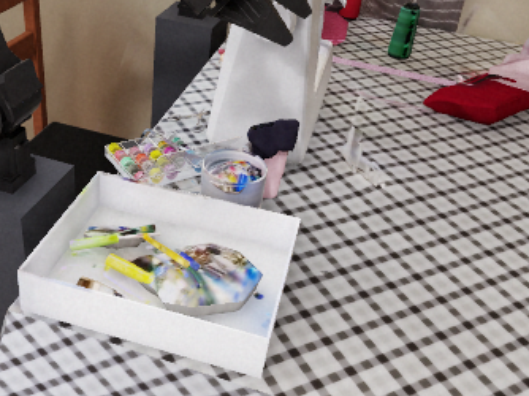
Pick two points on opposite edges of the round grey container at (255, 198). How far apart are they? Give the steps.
Physical size ≈ 8.1 cm
Opposite edges: (201, 169), (265, 182)
Apparent size = √((265 - 201)² + (182 - 169)²) = 65 px
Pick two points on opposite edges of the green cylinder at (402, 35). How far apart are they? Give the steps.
Physical size ≈ 11.8 cm
Opposite edges: (397, 59), (411, 2)
Apparent size = √((411 - 397)² + (59 - 2)²) = 59 px
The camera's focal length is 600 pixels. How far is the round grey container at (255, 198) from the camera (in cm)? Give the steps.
Depth = focal length × physical size / apparent size = 600 × 8.1 / 65 = 74.8 cm
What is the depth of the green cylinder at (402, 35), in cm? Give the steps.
Depth = focal length × physical size / apparent size = 600 × 11.8 / 59 = 120.0 cm
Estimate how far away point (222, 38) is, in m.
1.50
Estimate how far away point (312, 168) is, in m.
0.92
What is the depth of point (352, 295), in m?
0.70
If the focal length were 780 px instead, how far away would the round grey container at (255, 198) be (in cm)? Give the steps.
Depth = focal length × physical size / apparent size = 780 × 8.1 / 65 = 97.2 cm
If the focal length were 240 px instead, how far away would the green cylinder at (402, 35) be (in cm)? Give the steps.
Depth = focal length × physical size / apparent size = 240 × 11.8 / 59 = 48.0 cm
